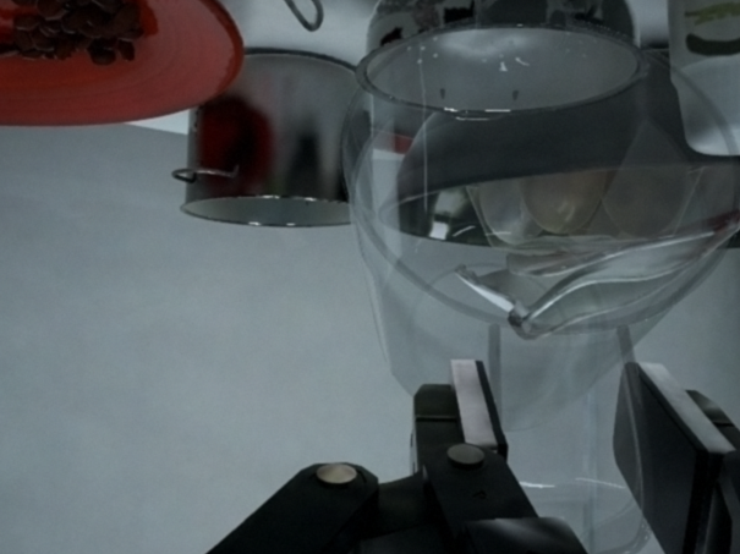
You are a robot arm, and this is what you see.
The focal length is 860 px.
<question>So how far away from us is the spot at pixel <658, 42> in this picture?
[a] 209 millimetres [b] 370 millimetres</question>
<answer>b</answer>
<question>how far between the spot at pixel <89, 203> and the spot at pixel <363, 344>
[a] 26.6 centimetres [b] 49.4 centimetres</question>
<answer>a</answer>
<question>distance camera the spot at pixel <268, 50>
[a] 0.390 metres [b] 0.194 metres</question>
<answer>a</answer>
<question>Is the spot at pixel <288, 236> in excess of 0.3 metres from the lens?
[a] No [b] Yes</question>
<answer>b</answer>
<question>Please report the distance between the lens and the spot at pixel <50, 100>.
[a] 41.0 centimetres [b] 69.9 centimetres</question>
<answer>a</answer>
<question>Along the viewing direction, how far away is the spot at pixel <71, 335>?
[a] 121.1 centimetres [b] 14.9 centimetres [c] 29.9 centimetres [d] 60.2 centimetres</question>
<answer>d</answer>
